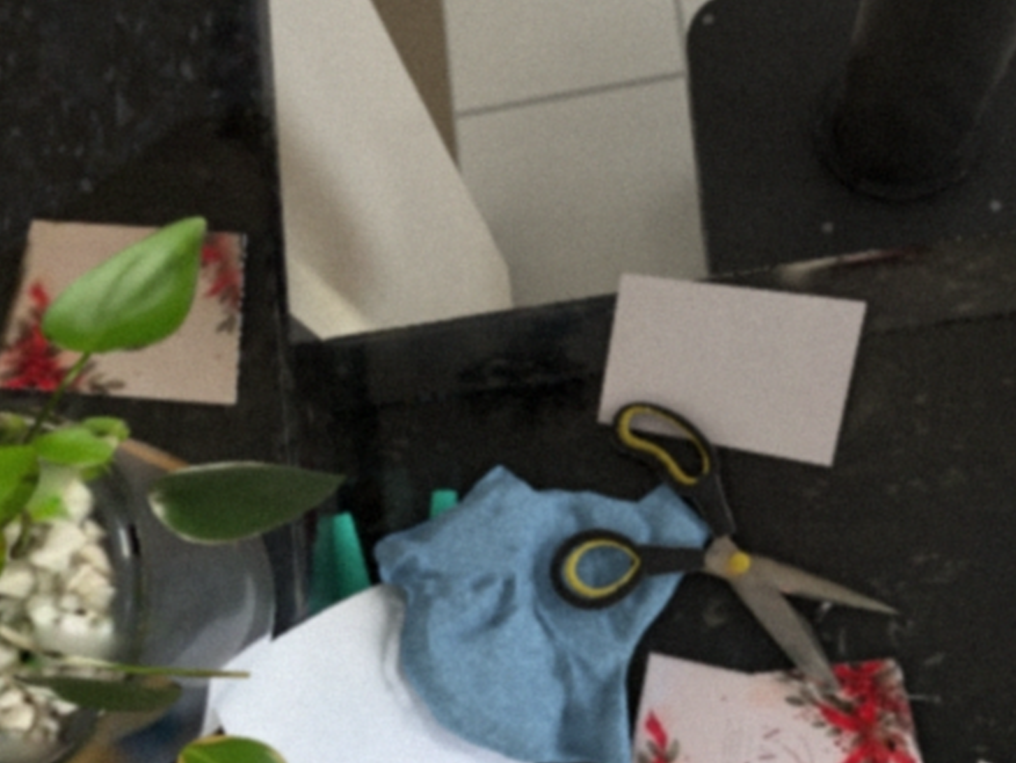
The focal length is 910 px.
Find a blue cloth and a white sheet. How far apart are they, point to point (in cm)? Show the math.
Blue cloth: pixel (476, 673), depth ~ 50.8 cm
White sheet: pixel (787, 404), depth ~ 56.0 cm
Gap in the image plane ~ 24.2 cm
Depth gap = 56.0 - 50.8 = 5.2 cm
Distance = sqrt(gap in the image plane**2 + depth gap**2) = sqrt(24.2**2 + 5.2**2) = 24.8 cm
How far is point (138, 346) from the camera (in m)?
0.324
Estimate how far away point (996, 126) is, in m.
1.090
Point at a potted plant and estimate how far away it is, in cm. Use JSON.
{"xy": [45, 550], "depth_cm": 38.6}
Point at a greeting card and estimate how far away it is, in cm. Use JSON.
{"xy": [859, 680], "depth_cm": 53.2}
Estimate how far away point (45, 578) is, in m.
0.384
